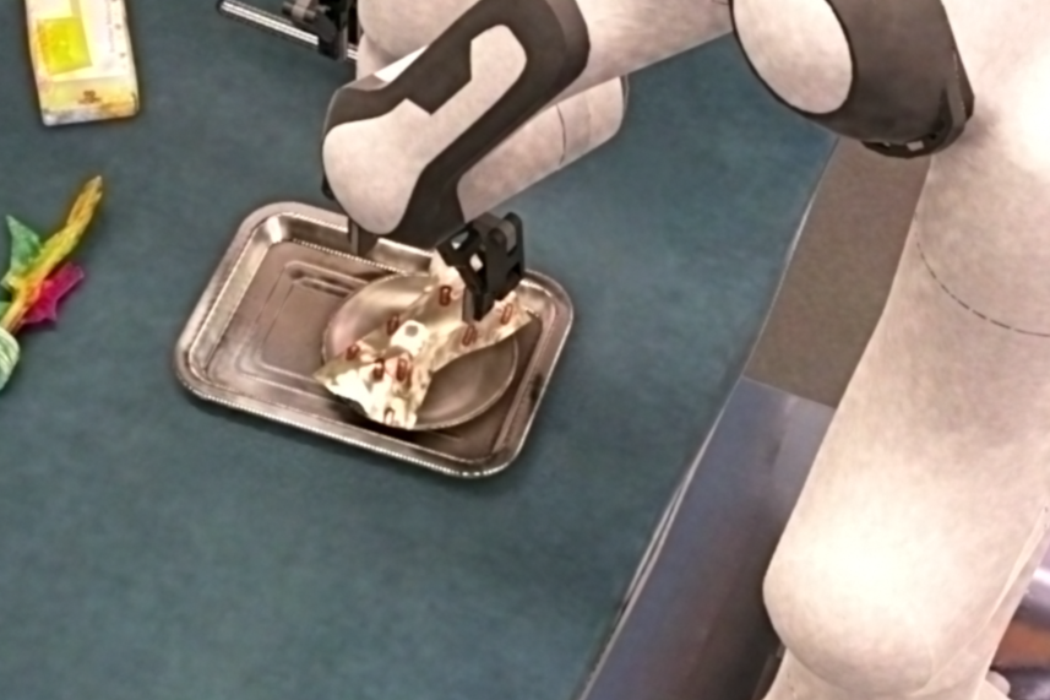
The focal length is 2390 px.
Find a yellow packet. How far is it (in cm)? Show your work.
Position in the image: (94, 47)
Endpoints: (30, 50), (129, 37)
Apparent size = √((129 - 30)² + (50 - 37)²) = 100 px
Physical size ≈ 7.4 cm
Depth = focal length × physical size / apparent size = 2390 × 7.4 / 100 = 176.9 cm
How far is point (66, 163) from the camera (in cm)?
174.8
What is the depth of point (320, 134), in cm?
178.5
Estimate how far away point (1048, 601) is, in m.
1.550
